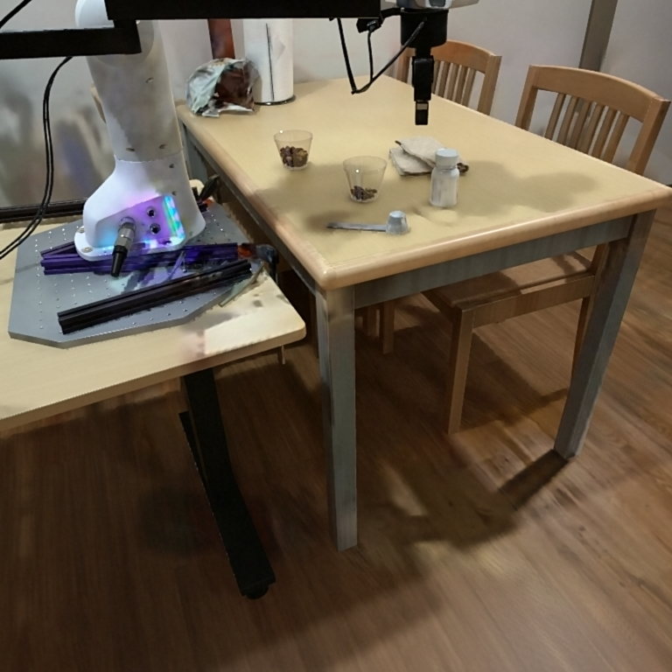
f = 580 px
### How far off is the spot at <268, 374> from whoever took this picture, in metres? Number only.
1.93

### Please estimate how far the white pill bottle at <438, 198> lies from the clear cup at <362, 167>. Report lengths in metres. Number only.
0.17

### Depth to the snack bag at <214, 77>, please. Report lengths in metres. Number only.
1.66

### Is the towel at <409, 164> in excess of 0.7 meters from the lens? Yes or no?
Yes.

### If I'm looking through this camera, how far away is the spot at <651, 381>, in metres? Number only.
1.84

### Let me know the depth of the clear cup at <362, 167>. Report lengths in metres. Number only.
1.15

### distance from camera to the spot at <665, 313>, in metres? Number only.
2.15

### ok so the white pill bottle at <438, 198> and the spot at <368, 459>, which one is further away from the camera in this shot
spot at <368, 459>

